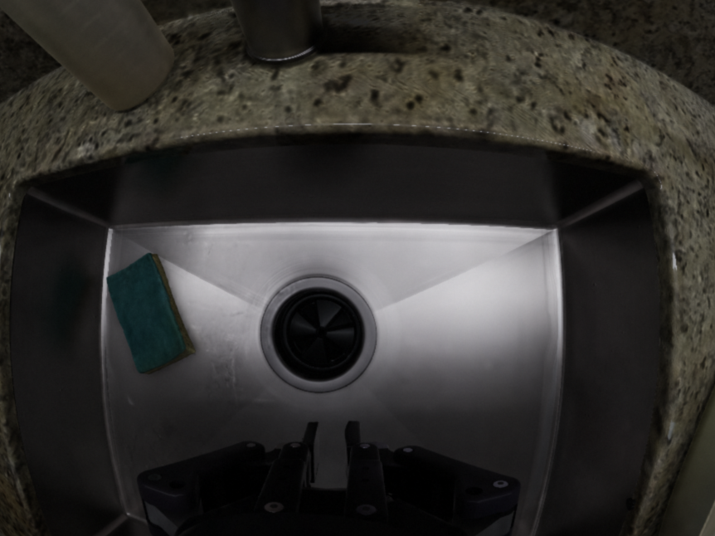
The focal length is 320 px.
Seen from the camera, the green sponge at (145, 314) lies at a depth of 27.9 cm.
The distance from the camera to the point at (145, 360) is 27.3 cm.
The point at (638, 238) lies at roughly 18.9 cm from the camera.
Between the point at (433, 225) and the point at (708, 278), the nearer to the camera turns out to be the point at (708, 278).
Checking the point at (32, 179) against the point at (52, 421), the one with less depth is the point at (32, 179).
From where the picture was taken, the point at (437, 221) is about 30.6 cm away.
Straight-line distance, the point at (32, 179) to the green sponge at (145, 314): 17.6 cm.
